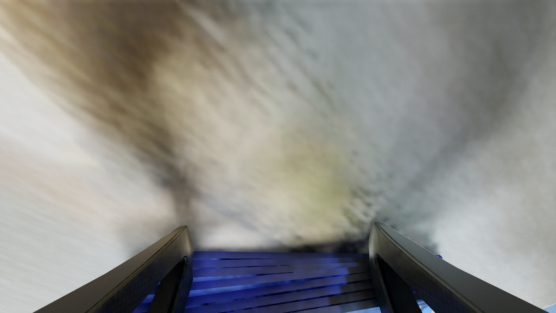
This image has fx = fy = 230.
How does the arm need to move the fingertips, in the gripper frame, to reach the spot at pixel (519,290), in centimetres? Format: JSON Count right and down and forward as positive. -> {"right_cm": 13.5, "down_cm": 5.1, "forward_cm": 1.0}
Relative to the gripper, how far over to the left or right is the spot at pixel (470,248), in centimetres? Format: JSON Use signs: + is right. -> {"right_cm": 9.1}
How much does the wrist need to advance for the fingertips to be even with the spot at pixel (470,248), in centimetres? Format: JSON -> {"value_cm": 0.7}
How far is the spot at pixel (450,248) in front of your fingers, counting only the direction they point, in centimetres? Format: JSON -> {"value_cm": 0.6}
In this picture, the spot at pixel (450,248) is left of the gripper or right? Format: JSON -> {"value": "right"}
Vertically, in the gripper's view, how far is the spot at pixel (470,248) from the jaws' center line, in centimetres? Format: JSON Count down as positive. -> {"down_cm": 1.5}
